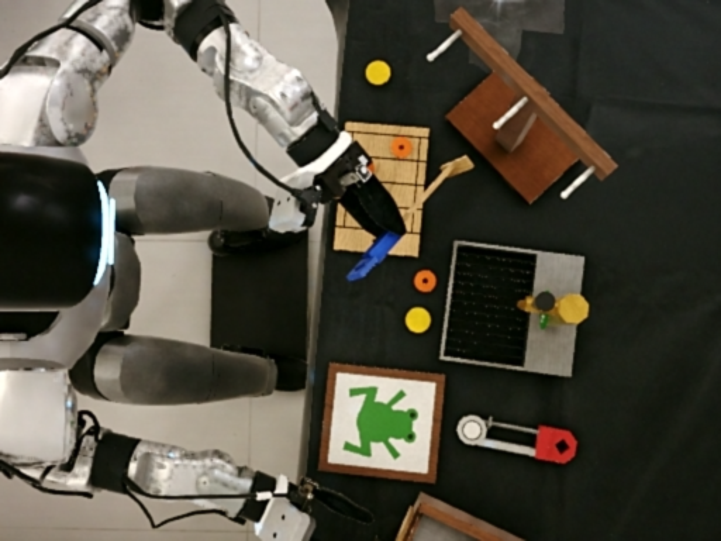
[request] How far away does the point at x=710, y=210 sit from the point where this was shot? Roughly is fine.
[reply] 1.06 m
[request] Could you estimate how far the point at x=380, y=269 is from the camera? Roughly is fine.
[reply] 1.07 m
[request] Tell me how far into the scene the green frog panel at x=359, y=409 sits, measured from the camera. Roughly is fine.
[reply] 1.05 m
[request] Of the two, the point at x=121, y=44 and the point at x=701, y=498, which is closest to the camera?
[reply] The point at x=121, y=44
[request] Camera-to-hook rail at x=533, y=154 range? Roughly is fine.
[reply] 1.06 m
